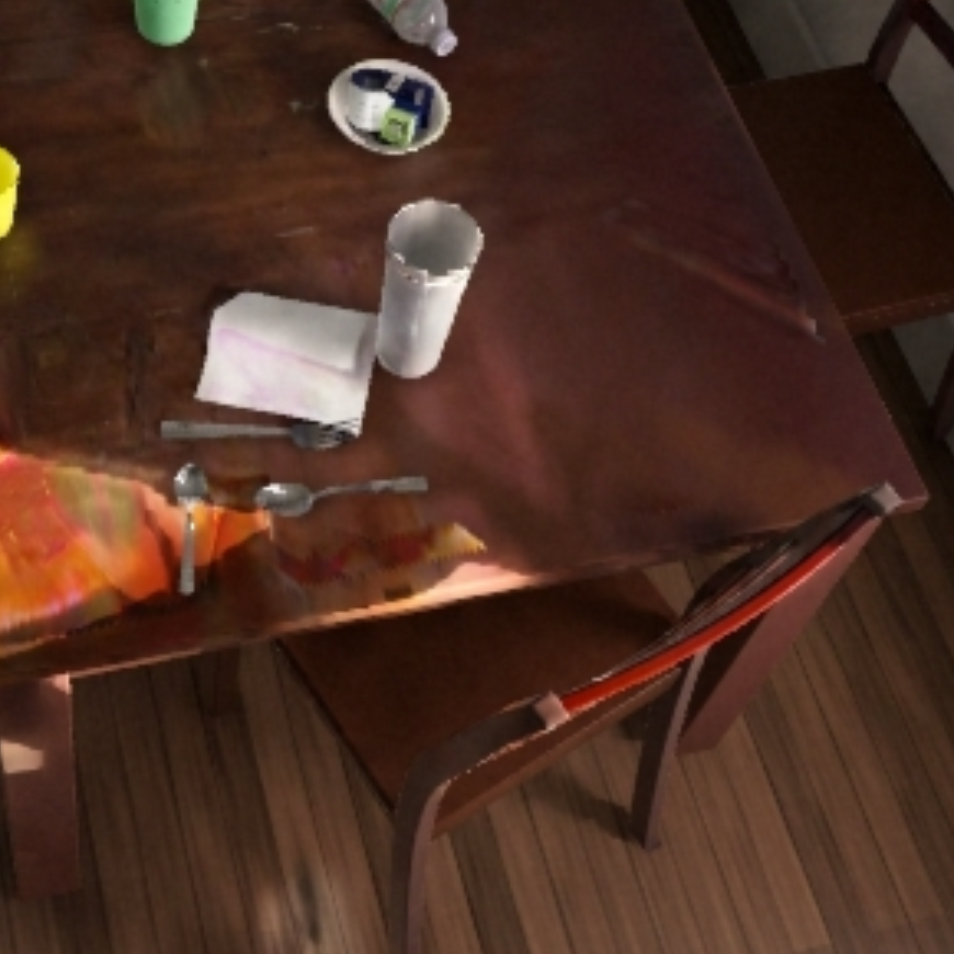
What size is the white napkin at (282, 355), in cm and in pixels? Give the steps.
Actual span ≈ 17.1 cm
Edges: (207, 339), (371, 374)
Apparent span = √((371 − 207)² + (374 − 339)²) = 168 px
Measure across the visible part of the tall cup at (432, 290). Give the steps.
Actual span ≈ 7.3 cm
Edges: (385, 283), (460, 295)
Apparent span = √((460 − 385)² + (295 − 283)²) = 76 px
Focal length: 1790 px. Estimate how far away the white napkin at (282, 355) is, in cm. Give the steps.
Distance from the camera = focal length × actual span ÷ apparent span = 1790 × 17.1 ÷ 168 = 182.2 cm
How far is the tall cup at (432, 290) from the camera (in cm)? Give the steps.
Distance from the camera = focal length × actual span ÷ apparent span = 1790 × 7.3 ÷ 76 = 171.9 cm
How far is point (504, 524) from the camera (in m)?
1.777
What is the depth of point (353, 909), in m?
2.293
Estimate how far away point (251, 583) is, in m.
1.702
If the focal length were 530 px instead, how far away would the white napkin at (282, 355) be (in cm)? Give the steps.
Distance from the camera = focal length × actual span ÷ apparent span = 530 × 17.1 ÷ 168 = 53.9 cm
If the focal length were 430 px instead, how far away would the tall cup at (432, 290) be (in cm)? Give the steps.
Distance from the camera = focal length × actual span ÷ apparent span = 430 × 7.3 ÷ 76 = 41.3 cm
